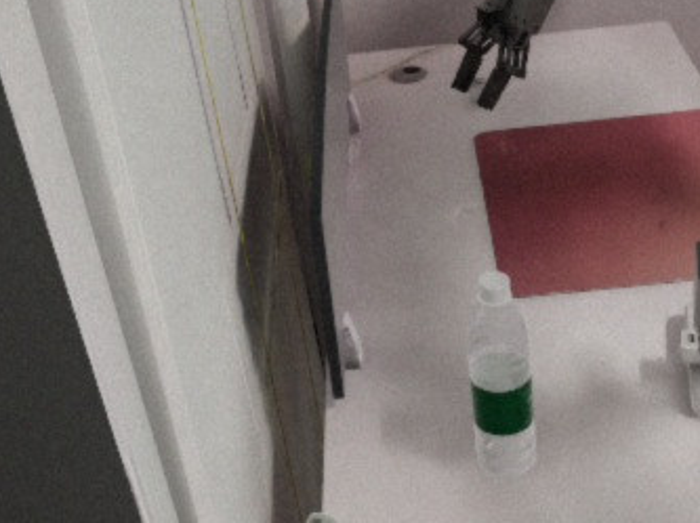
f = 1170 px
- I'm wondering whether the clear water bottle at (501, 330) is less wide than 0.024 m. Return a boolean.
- false
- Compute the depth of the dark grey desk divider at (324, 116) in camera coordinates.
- Approximately 1.36 m.
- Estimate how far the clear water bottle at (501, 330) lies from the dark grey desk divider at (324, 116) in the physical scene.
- About 0.39 m.
